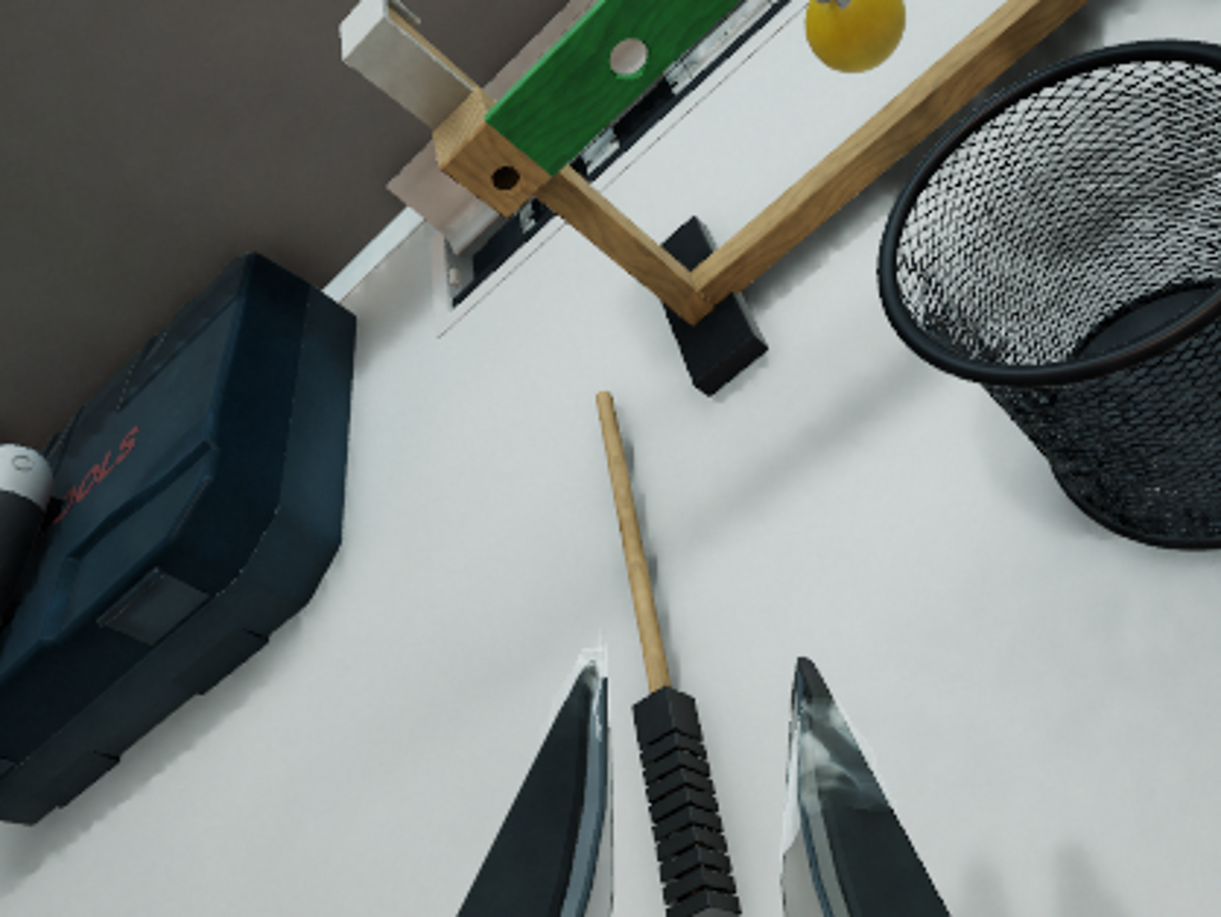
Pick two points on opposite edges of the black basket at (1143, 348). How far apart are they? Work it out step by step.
True size ≈ 13.0 cm
Edge pixels: (1052, 64), (1192, 551)
Size in pixels = √((1192 − 1052)² + (551 − 64)²) = 507 px
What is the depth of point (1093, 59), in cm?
22.3
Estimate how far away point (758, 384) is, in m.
0.390
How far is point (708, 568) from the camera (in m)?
0.357
